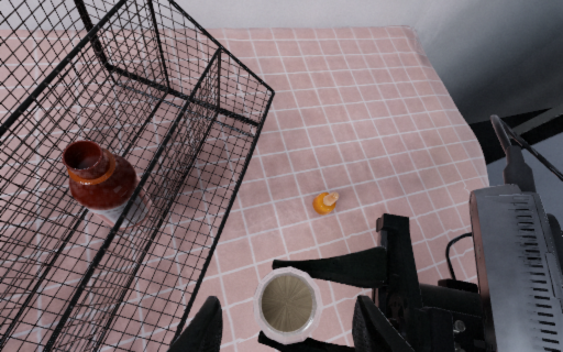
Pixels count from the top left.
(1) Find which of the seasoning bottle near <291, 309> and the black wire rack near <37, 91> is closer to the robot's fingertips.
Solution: The seasoning bottle
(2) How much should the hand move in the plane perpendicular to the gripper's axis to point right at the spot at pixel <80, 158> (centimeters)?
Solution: 15.0 cm to the left, 4.7 cm up
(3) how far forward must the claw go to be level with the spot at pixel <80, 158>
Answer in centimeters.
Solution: Around 9.5 cm
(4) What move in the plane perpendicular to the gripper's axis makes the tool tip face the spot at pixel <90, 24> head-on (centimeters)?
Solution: 22.4 cm to the left, 16.3 cm up
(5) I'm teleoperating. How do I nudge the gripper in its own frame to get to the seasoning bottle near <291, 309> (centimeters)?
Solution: 0.3 cm to the right, 1.8 cm down, 1.9 cm forward
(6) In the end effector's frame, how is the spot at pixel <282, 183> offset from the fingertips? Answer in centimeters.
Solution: 0.2 cm to the left, 4.8 cm down, 29.6 cm forward
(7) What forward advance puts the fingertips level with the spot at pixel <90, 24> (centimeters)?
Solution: Around 25.9 cm
